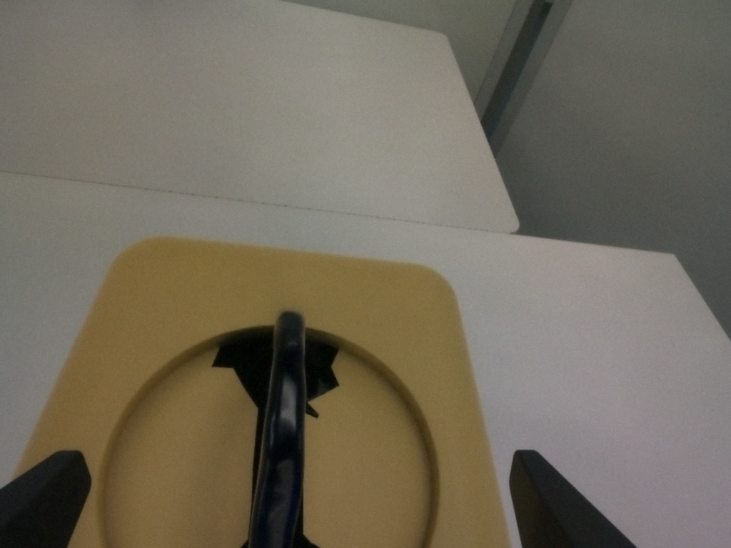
Query: Q: distance between the point at 372,143 and the point at 687,235?
[A] 29 inches
[B] 50 inches
[C] 10 inches
[D] 17 inches
Result: A
Query: I need to know which of the point at 687,235 and the point at 138,527 is farther from the camera.
[A] the point at 687,235
[B] the point at 138,527
Result: A
Query: Which has the larger distance to the camera, the point at 134,454 or the point at 372,143?
[A] the point at 372,143
[B] the point at 134,454
Result: A
